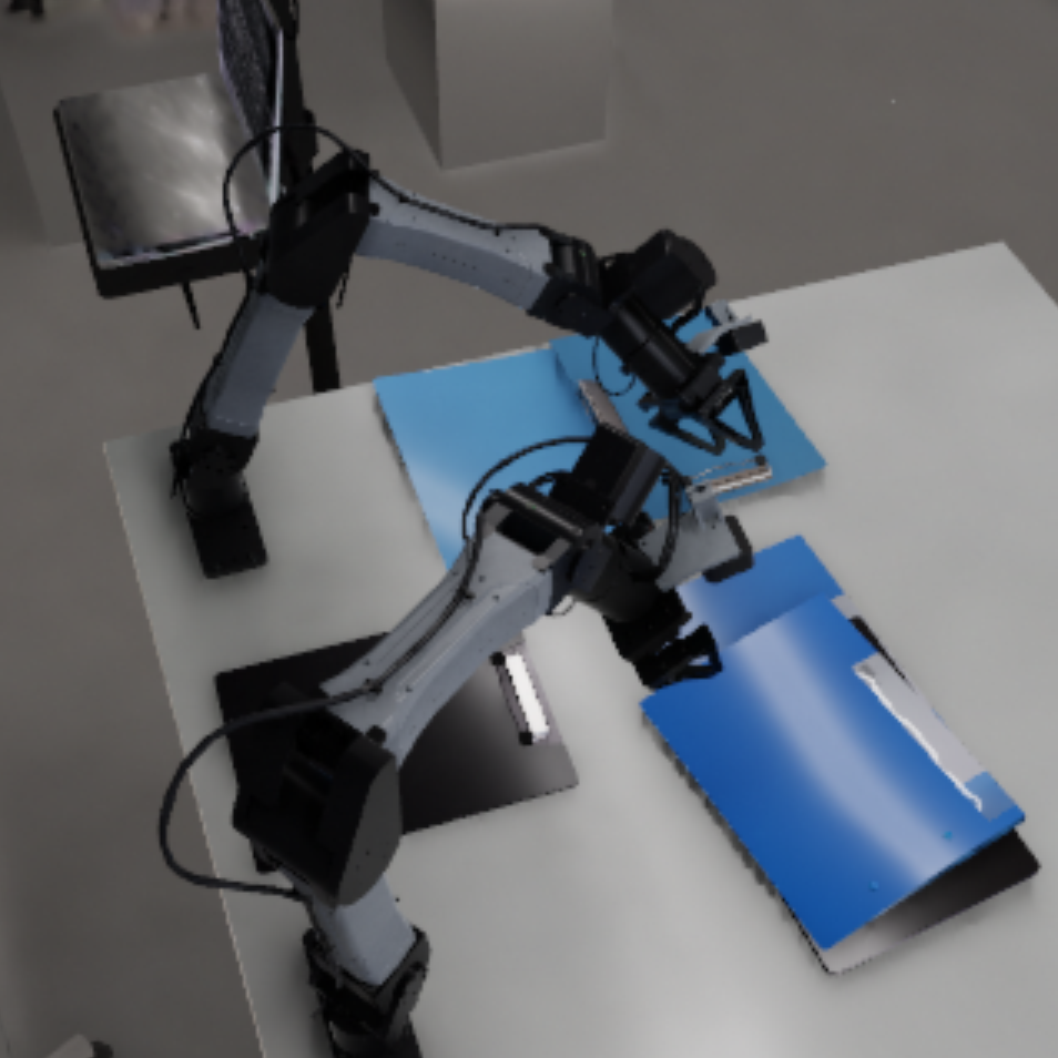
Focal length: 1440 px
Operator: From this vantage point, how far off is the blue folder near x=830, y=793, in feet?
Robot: About 4.4 feet
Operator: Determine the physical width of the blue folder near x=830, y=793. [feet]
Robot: About 1.0 feet
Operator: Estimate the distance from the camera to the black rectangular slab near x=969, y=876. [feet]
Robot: About 4.3 feet
